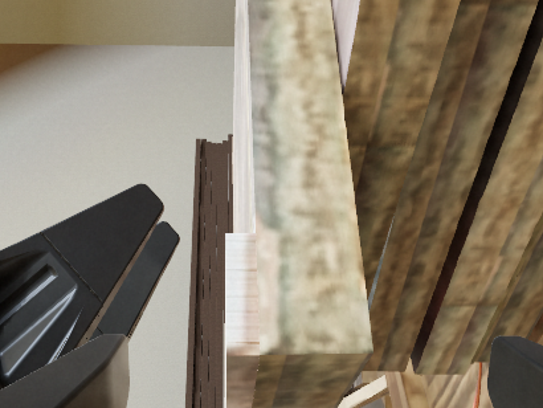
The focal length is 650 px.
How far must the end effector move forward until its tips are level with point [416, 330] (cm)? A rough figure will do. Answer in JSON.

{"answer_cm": 12}

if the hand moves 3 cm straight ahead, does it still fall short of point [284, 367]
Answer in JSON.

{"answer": false}

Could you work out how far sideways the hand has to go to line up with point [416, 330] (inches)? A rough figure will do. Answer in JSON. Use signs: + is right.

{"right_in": 2}

